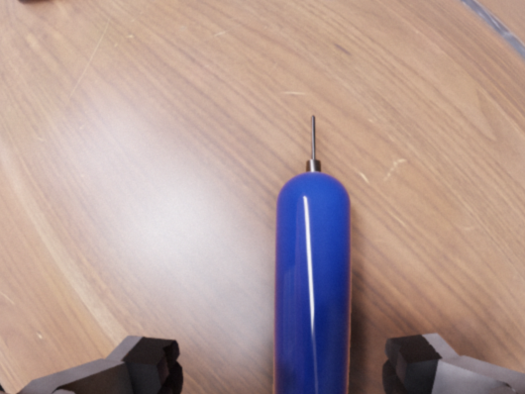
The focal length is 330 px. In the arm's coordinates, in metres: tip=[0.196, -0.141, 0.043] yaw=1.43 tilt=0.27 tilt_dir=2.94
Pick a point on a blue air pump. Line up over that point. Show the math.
Blue air pump: pixel (303, 243)
Going straight down, the gripper lands at: (280, 329)
Gap right in the picture ≈ 0.010 m
Gap up in the picture ≈ 0.038 m
Picture right, in the arm's axes = (cos(yaw), sin(yaw)) = (cos(1.43), sin(1.43)) = (0.140, 0.990)
Picture up, in the arm's axes = (-sin(yaw), cos(yaw)) = (-0.990, 0.140)
Move = gap right * picture right + gap up * picture up = 0.010 * (0.140, 0.990) + 0.038 * (-0.990, 0.140) = (-0.036, 0.015) m
Target = tip + move = (0.196, -0.141) + (-0.036, 0.015) = (0.160, -0.126) m
Length of the move = sqrt((-0.036)^2 + 0.015^2) = 0.039 m
Lined up before moving (within 0.02 m)? 0.039 >= 0.02, so no
